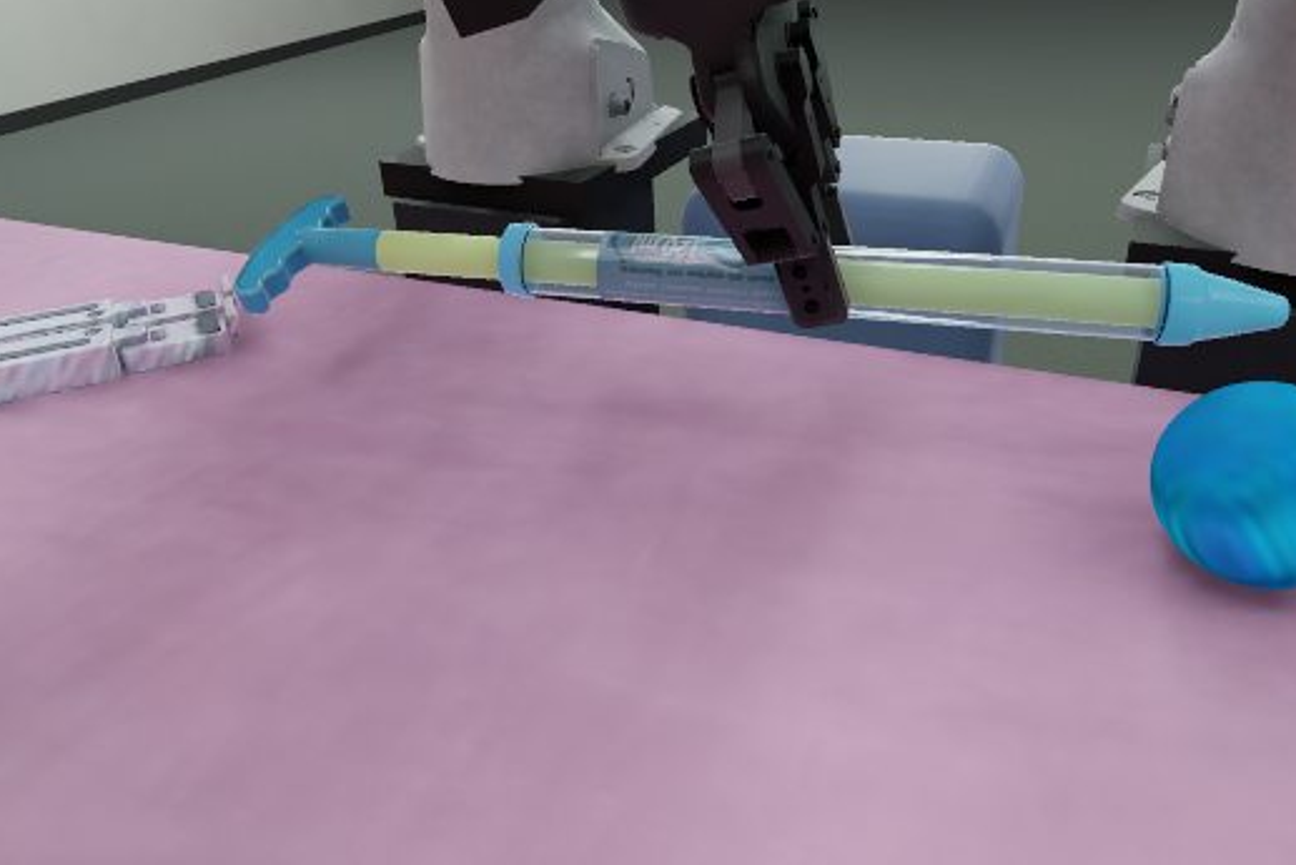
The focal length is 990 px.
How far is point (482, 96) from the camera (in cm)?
65.8
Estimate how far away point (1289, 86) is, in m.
0.467
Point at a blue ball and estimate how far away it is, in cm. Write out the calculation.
Pixel: (1239, 447)
Opposite edges: (1269, 381), (1269, 588)
Apparent span = 588 - 381 = 207 px
Actual span: about 6.2 cm
Depth = focal length * actual span / apparent span = 990 * 6.2 / 207 = 29.7 cm
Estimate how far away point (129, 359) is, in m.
0.477
